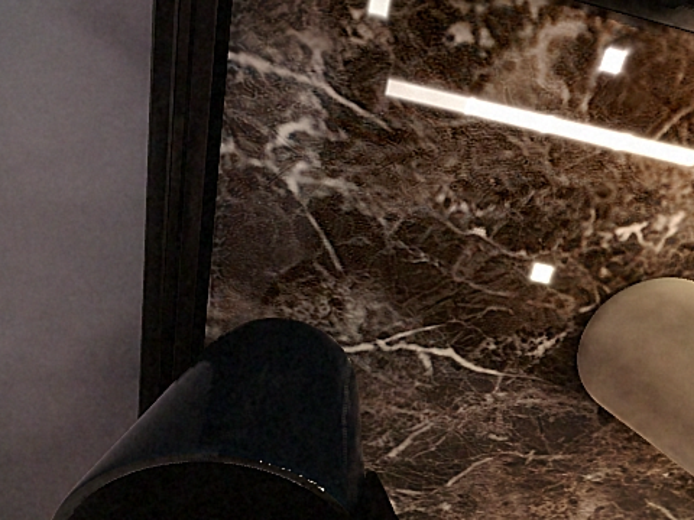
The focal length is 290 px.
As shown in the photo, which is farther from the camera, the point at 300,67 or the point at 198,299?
the point at 198,299

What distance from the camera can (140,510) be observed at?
115mm

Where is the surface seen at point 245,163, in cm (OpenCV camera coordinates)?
(-5.8, -5.6, 17.7)

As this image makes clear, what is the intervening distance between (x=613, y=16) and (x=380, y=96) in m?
0.13

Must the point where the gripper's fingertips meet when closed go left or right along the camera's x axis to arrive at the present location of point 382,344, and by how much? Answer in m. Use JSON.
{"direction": "right", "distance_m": 0.020}

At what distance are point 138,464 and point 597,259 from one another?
0.787 ft

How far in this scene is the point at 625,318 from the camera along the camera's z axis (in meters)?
0.16

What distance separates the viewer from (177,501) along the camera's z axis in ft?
0.42

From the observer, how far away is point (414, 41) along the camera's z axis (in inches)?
6.15

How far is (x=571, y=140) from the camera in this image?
160mm

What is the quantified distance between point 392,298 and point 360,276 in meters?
0.03

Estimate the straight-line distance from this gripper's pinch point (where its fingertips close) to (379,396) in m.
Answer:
0.10

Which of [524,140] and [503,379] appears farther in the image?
[503,379]

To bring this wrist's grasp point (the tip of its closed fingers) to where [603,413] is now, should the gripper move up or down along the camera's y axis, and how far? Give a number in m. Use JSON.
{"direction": "down", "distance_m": 0.026}

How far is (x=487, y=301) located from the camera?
0.18 meters

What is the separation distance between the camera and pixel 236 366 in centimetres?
10.9

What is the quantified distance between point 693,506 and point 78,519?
0.40 meters

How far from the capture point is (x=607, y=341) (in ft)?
0.53

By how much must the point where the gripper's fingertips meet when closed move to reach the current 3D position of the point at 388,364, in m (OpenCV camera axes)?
(0.025, -0.014, 0.088)

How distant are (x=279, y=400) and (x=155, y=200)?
0.20 m

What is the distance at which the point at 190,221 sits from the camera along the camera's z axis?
22.7 centimetres

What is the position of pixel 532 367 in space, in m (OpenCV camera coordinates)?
(0.132, 0.076, 0.193)

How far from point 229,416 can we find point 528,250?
18.2 cm

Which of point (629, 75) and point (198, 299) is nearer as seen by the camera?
point (629, 75)

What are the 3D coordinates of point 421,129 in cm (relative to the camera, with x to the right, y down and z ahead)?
(4.5, -7.6, 16.5)
